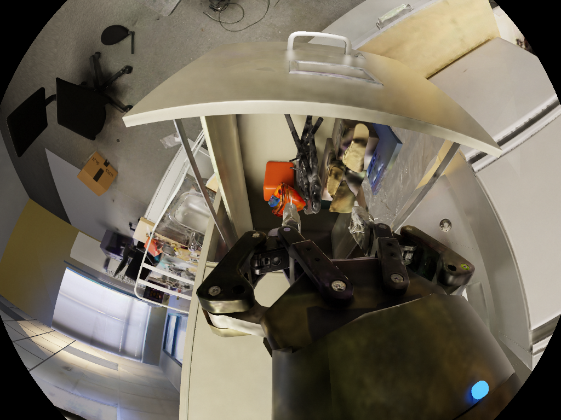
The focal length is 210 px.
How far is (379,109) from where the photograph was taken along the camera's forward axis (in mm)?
116

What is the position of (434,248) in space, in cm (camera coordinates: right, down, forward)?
(8.8, 2.2, 9.3)

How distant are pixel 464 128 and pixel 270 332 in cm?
21.2

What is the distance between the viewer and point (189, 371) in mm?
226

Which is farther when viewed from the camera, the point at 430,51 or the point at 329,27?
the point at 329,27

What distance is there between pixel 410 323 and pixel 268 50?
0.323 metres

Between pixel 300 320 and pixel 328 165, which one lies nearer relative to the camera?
pixel 300 320

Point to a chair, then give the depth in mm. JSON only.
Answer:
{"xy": [77, 100], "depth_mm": 768}

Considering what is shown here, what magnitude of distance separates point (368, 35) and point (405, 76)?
404 millimetres

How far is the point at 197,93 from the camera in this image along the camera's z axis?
5.05 inches

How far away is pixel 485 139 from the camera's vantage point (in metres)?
0.118

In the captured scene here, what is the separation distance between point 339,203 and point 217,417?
48.7cm

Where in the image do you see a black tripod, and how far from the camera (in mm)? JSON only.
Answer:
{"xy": [315, 188], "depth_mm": 290}

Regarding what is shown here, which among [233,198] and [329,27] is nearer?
[233,198]

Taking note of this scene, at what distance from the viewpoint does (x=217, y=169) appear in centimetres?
33.2

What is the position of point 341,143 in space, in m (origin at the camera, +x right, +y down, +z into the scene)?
(0.117, -0.129, 0.371)

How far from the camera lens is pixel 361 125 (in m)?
0.302

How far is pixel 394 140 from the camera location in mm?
289

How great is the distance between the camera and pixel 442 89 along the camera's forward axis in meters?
0.324
